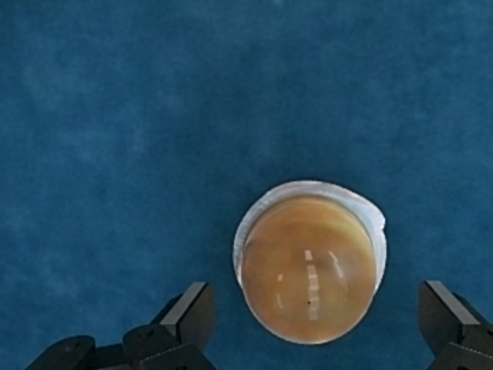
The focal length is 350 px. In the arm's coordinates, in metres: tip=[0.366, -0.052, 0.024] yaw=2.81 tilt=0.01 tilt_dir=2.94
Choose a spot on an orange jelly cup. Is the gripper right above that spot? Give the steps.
Orange jelly cup: at (316, 232)
Where the gripper would land: (311, 256)
Error right in the image ≈ 0.002 m
Error up in the image ≈ 0.026 m
Image right, in the arm's axes = (cos(yaw), sin(yaw)) = (cos(2.81), sin(2.81)) = (-0.946, 0.326)
Image up, in the arm's axes = (-sin(yaw), cos(yaw)) = (-0.326, -0.946)
Move = error right · image right + error up · image up = 0.002 · (-0.946, 0.326) + 0.026 · (-0.326, -0.946) = (-0.010, -0.024) m
Goal = tip + move = (0.366, -0.052) + (-0.010, -0.024) = (0.356, -0.076) m
Distance to move = √((-0.010)² + (-0.024)²) = 0.026 m
Lined up (within 0.02 m)? 0.026 ≥ 0.02, so no
